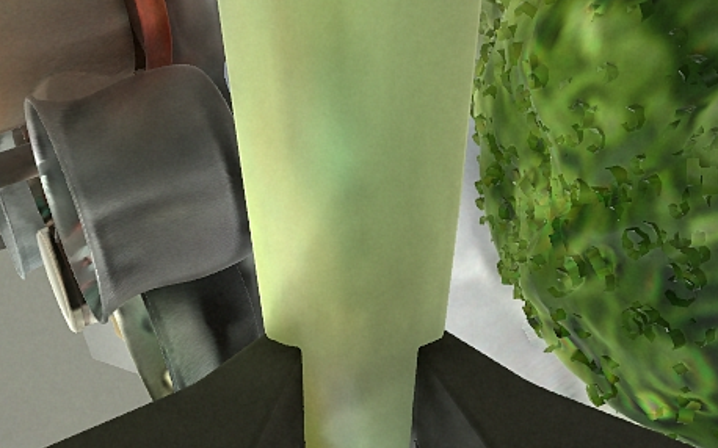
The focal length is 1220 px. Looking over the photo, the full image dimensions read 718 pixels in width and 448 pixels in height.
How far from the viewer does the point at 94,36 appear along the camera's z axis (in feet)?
2.720

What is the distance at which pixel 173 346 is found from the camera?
2.837 ft

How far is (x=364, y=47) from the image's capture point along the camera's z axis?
8.2 centimetres

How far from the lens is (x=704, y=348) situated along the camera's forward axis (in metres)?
0.288

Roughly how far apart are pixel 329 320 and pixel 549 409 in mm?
26

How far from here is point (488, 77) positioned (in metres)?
0.355

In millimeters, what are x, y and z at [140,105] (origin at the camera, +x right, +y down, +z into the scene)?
(-137, -74, 763)

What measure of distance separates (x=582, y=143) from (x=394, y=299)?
0.205 metres

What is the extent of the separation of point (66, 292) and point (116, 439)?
93.5 centimetres

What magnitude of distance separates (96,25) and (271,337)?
2.447ft

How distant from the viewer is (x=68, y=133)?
74.2 centimetres

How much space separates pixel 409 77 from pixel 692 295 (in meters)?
0.216

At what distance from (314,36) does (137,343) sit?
95.2cm

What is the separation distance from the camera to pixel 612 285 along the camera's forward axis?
30.1cm

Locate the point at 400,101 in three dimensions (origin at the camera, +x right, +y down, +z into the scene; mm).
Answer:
(3, -9, 87)

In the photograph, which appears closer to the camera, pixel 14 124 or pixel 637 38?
pixel 637 38

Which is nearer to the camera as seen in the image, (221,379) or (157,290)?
(221,379)

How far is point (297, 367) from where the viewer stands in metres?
0.106

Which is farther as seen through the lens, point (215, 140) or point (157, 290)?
point (157, 290)

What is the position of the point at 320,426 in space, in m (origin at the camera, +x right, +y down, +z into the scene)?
(-0.004, 0.020, 0.120)

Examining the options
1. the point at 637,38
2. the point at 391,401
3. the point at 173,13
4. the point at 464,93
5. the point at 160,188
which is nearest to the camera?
the point at 464,93

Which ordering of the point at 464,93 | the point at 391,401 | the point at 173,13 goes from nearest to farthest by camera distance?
the point at 464,93 → the point at 391,401 → the point at 173,13

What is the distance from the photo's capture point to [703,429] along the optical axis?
1.012 feet
